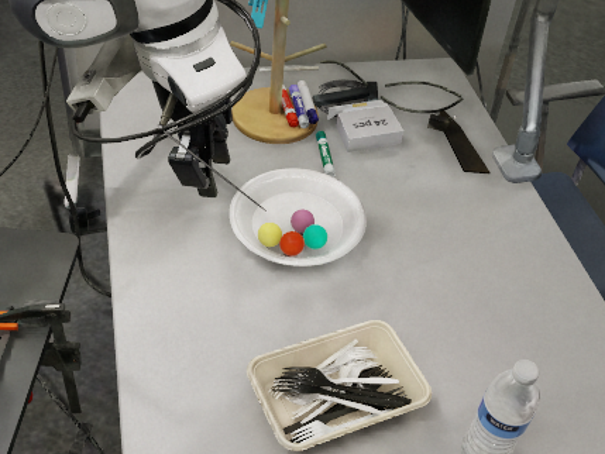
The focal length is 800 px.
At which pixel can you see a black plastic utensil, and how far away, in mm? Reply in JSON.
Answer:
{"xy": [327, 416], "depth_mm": 1054}

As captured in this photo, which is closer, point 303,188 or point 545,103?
point 303,188

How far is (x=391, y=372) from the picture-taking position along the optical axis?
111.8cm

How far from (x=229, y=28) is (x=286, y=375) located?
1373 mm

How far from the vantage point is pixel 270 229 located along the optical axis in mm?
1262

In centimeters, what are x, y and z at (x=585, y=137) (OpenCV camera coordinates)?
(67.4, -21.3, 188.7)

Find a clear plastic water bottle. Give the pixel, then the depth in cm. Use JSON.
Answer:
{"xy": [490, 453], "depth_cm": 98.6}

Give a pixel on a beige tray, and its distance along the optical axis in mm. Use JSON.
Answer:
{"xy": [375, 329], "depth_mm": 1134}

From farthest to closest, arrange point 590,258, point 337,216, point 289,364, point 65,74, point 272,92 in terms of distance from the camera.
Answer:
point 65,74 → point 590,258 → point 272,92 → point 337,216 → point 289,364

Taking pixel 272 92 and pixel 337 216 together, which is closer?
pixel 337 216

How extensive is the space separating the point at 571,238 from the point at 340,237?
717 mm

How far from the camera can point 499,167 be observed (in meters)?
1.479

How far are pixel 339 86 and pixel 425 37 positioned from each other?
84.6 centimetres

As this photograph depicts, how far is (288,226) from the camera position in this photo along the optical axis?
132.6 cm

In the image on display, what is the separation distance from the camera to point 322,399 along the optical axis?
107.1 cm

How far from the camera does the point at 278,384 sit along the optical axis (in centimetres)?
108.6

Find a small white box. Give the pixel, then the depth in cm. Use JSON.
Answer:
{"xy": [354, 131], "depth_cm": 147.7}

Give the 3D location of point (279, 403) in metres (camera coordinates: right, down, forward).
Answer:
(-0.031, 0.240, 1.077)

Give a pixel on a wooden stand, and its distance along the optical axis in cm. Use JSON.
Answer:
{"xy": [267, 102], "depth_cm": 154.8}

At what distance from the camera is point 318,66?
166.8 cm

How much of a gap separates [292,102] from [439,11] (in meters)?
0.324

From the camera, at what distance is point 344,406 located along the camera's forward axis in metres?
1.072
